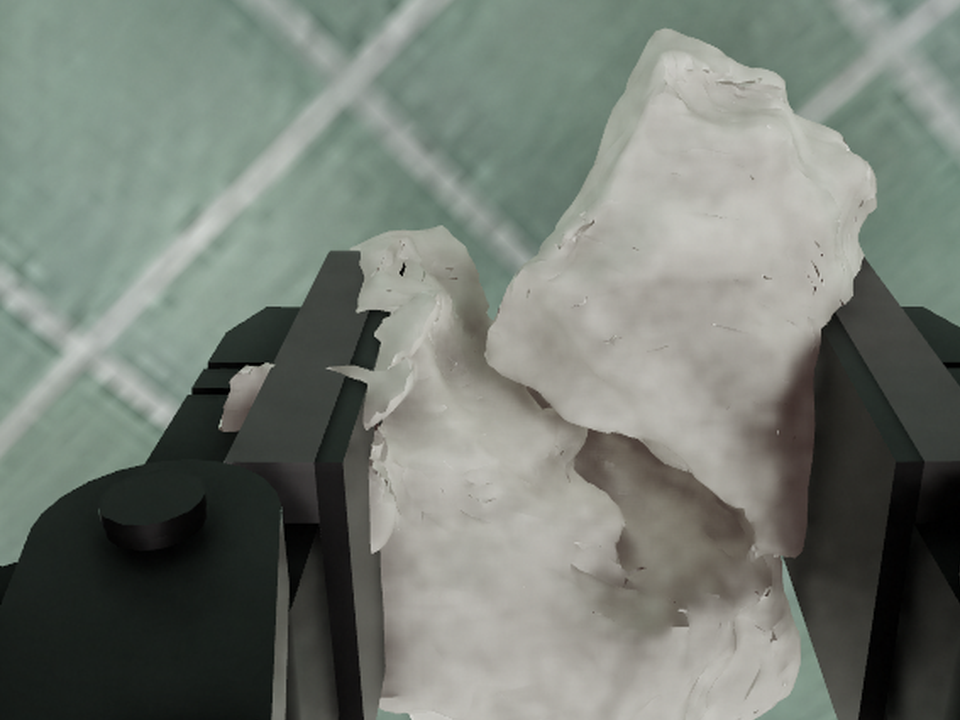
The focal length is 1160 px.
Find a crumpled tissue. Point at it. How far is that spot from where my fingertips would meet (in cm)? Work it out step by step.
Where the fingertips would meet: at (593, 387), depth ≈ 9.7 cm
Crumpled tissue: at (652, 507), depth ≈ 8.8 cm
Forward = object depth - fingertip depth = 8.8 - 9.7 = -0.9 cm
Right of the fingertips ≈ 0.4 cm
Down from the fingertips ≈ 0.9 cm
Distance = sqrt(forward^2 + right^2 + down^2) = sqrt((-0.9)^2 + 0.4^2 + 0.9^2) = 1.3 cm
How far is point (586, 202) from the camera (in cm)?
8.2
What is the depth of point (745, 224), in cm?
7.7
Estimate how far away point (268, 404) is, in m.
0.071
